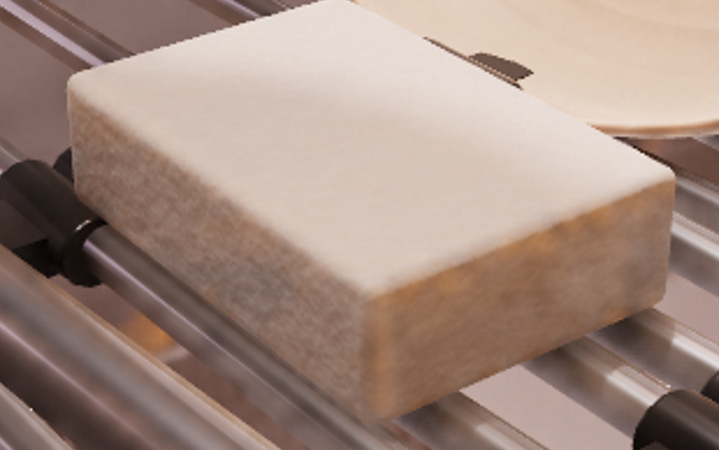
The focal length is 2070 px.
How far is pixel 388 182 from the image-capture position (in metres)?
0.239

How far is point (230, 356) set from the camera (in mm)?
244

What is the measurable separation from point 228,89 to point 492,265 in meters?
0.049

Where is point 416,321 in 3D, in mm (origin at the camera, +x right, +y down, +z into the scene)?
(6, 10, 225)

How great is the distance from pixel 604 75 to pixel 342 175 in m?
0.082

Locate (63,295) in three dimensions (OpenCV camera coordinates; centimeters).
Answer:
(-1.9, 0.5, 13.1)

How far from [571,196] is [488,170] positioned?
0.036 feet

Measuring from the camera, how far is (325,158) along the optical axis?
24.4 centimetres

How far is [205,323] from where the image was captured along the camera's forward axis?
0.249 metres

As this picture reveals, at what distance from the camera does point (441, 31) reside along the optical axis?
0.326 m

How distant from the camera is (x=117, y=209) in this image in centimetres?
26.2

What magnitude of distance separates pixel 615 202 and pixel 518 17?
0.094 metres

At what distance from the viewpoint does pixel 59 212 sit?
0.886 ft

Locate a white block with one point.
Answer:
[416,214]

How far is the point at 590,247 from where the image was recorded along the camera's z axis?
238 mm
